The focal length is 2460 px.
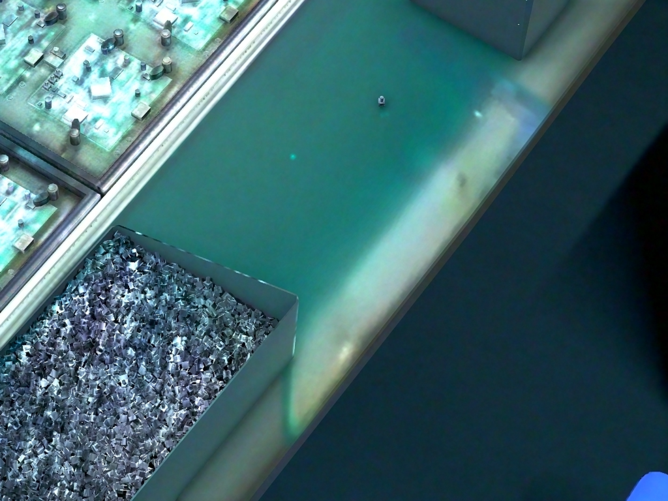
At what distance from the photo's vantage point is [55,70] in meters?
2.327

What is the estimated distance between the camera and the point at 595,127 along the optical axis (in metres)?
3.233

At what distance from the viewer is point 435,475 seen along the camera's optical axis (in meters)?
2.948

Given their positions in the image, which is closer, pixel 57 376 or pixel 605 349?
pixel 57 376

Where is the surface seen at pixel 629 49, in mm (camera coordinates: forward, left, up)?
(3304, -397, 269)

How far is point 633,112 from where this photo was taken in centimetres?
324.8

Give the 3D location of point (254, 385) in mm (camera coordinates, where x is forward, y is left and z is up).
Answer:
(2102, 68, -116)

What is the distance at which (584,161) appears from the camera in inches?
126.09

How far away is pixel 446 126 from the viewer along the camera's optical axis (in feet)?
7.557

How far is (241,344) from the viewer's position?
6.958ft

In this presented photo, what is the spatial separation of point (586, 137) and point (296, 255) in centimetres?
107.8

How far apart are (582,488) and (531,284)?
291 mm

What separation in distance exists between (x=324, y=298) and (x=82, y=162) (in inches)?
10.48

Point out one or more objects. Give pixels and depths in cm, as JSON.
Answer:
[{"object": "silver conveyor rails", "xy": [185, 109], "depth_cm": 229.8}]

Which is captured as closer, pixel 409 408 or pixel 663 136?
pixel 409 408

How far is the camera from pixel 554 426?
9.809 feet

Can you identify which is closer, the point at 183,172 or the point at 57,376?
the point at 57,376

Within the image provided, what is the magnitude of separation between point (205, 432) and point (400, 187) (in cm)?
34.3
